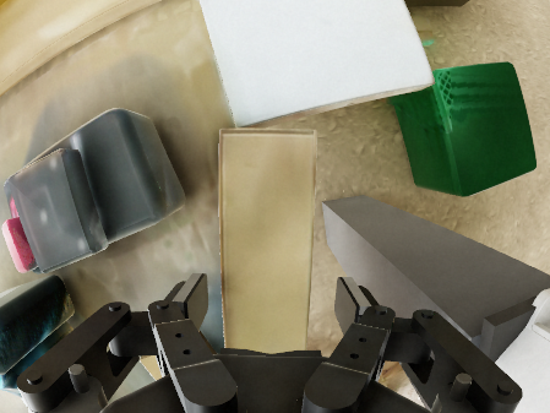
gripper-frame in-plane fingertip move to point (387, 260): Right by 149 millimeters, down by 56 millimeters
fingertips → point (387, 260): 264 millimeters
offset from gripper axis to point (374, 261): Right by 153 millimeters, down by 78 millimeters
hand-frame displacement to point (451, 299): Right by 166 millimeters, down by 53 millimeters, forward by 77 millimeters
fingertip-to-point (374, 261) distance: 323 millimeters
